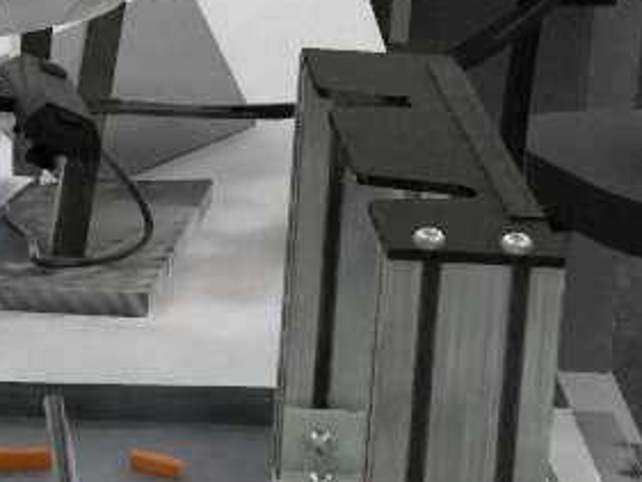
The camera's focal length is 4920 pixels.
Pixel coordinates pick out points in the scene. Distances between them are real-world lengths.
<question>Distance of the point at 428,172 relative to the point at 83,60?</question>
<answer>2.7 feet</answer>
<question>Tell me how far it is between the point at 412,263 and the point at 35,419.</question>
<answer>2.2 feet</answer>
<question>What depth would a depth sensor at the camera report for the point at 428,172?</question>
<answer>7.6 feet</answer>
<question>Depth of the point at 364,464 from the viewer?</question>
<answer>7.3 feet</answer>
